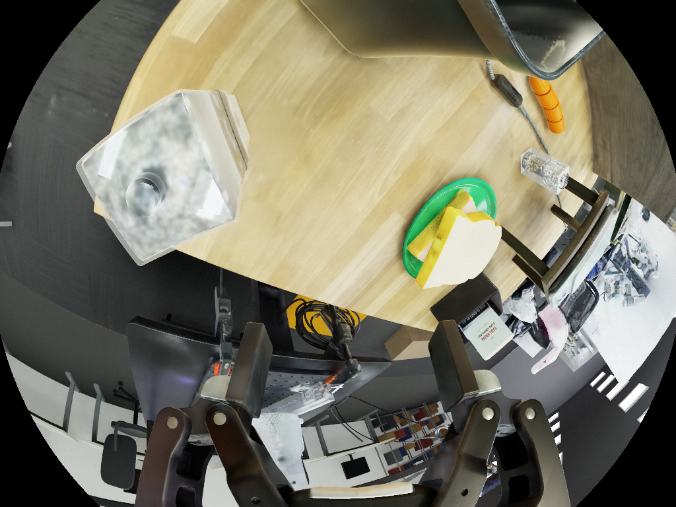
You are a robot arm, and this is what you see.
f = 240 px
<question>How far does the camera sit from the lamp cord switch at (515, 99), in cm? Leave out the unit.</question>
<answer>19.9</answer>
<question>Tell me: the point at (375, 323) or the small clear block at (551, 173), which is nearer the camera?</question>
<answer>small clear block at (551, 173)</answer>
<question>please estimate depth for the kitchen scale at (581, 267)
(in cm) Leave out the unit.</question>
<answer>22.8</answer>
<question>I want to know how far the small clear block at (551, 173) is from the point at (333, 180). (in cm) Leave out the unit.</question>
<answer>31.5</answer>
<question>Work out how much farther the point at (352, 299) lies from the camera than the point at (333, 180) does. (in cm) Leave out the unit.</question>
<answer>12.5</answer>
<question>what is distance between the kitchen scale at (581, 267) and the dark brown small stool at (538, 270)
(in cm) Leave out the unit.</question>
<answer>7.9</answer>
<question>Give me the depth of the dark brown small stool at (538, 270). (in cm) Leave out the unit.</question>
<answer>28.7</answer>
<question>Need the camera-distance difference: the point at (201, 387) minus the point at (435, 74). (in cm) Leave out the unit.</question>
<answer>20.7</answer>
